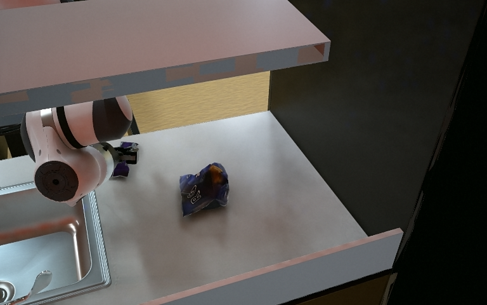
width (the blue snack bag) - 11 centimeters
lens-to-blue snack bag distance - 101 centimeters
